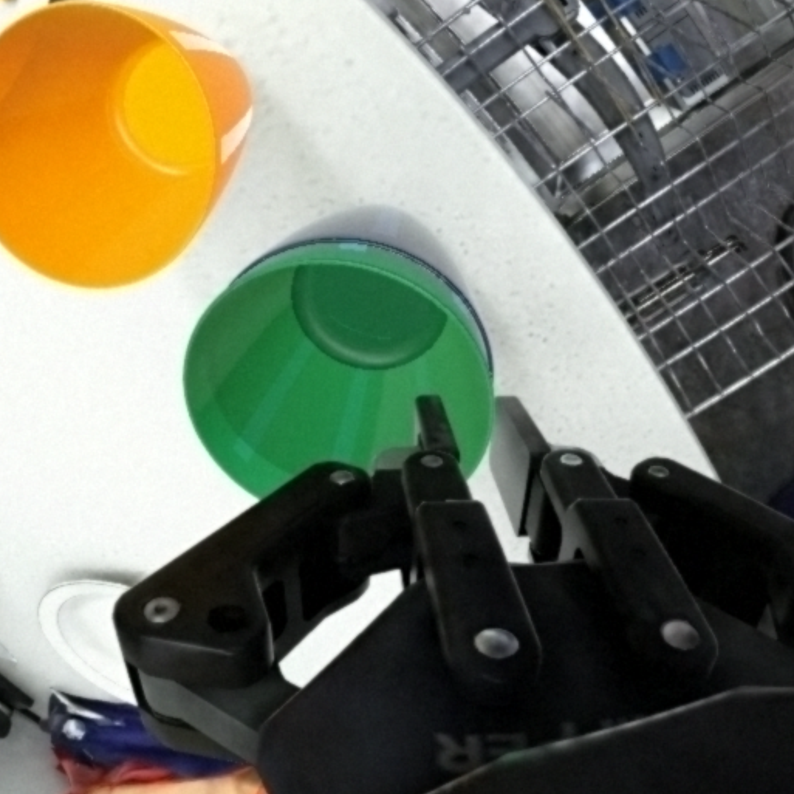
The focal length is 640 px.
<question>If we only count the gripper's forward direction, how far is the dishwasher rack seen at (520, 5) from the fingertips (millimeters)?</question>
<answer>About 318mm, forward only.</answer>
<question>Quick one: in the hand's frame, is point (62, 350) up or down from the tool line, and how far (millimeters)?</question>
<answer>The TCP, moving up or down in the gripper's frame to center on point (62, 350), needs to go 13mm down.</answer>
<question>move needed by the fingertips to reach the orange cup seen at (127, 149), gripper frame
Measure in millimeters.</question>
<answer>112mm to the left, 76mm up and 69mm forward, gripper frame.</answer>
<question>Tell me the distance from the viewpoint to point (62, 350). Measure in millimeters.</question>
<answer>It's 280mm away.</answer>
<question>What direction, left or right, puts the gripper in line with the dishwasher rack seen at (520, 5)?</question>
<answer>From what I can see, right.</answer>
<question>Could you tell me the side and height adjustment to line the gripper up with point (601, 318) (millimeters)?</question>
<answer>It needs 64mm to the right and 16mm up.</answer>
